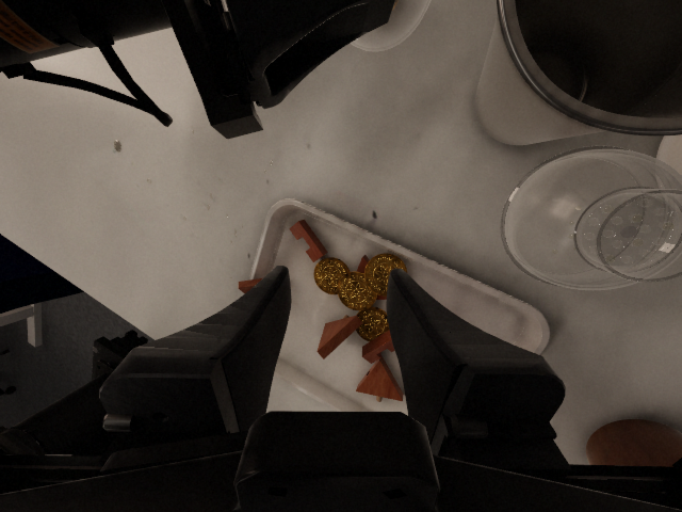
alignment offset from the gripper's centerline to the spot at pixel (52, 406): left: 0.308 m / down: 0.207 m
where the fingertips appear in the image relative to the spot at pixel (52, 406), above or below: above
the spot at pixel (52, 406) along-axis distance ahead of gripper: 0.069 m
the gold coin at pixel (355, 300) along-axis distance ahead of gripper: 0.079 m
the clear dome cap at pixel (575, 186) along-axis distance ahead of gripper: 0.034 m
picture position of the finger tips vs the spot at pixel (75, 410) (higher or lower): higher
